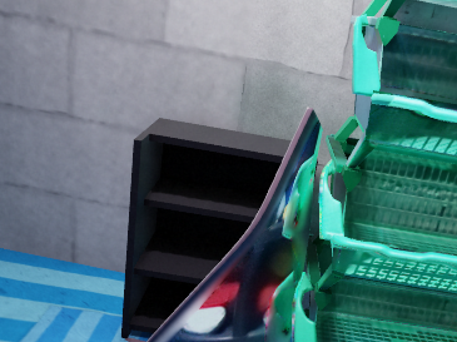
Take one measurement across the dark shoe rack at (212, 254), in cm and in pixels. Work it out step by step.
True size ≈ 35.4 cm
Edge pixels: (129, 221), (307, 244)
Apparent size = √((307 - 129)² + (244 - 221)²) = 179 px
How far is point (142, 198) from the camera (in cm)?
101.2
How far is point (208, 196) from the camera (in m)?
1.11
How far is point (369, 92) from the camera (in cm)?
73.8
